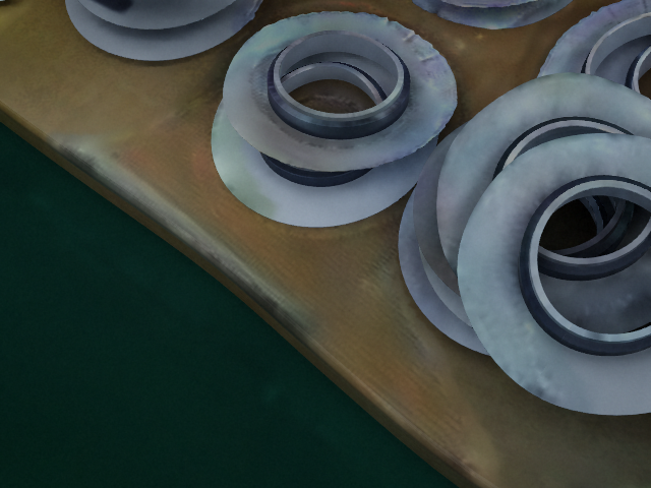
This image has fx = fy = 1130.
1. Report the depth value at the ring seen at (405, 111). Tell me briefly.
Roughly 53.8 cm.
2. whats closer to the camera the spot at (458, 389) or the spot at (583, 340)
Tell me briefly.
The spot at (583, 340), I think.
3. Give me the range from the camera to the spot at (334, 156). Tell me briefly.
The depth is 51.8 cm.
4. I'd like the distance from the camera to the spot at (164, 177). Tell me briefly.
Roughly 55.1 cm.
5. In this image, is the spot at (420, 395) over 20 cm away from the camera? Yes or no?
Yes
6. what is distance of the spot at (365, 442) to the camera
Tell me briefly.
Its depth is about 50.1 cm.
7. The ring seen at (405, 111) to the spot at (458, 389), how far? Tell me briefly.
The distance is about 13.9 cm.
